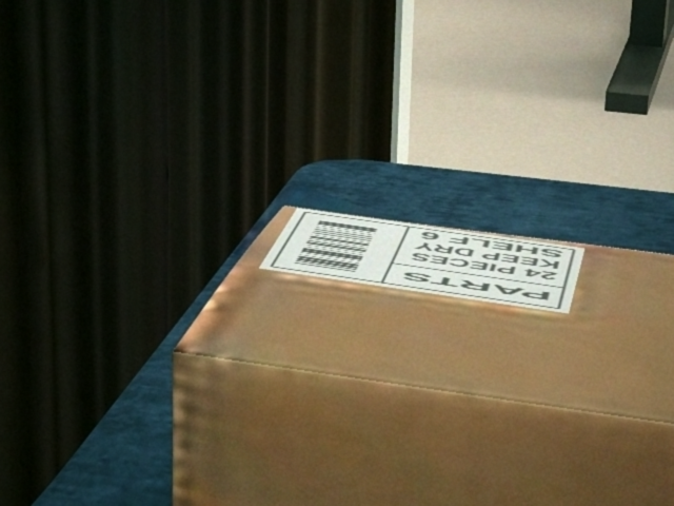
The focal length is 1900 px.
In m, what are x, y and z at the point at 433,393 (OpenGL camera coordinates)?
(0.020, -0.029, -0.395)

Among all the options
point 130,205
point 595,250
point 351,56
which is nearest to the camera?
point 595,250

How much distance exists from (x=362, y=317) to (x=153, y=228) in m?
0.332

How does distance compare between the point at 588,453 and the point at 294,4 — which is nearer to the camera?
the point at 588,453

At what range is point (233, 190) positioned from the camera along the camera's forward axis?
31.23 inches

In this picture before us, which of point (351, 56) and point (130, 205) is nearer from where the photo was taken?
point (130, 205)

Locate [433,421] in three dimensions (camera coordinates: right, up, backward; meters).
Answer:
(0.020, -0.035, -0.397)

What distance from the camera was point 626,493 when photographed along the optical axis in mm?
391

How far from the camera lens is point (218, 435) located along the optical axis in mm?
413

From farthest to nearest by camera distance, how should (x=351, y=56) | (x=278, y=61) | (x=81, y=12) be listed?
(x=351, y=56) → (x=278, y=61) → (x=81, y=12)

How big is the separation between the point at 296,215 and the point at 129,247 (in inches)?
10.37

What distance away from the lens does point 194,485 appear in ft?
1.373

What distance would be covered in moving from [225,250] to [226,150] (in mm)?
44

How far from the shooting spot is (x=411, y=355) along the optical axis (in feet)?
1.340

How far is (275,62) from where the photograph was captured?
80.6cm

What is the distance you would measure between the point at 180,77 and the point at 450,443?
1.212ft

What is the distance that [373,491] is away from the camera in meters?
0.406

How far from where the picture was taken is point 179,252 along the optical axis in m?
0.767

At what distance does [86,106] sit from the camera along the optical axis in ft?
2.260

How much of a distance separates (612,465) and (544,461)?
0.014m

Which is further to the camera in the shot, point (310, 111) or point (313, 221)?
point (310, 111)

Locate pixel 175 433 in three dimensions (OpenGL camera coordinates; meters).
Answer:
(-0.035, -0.040, -0.416)
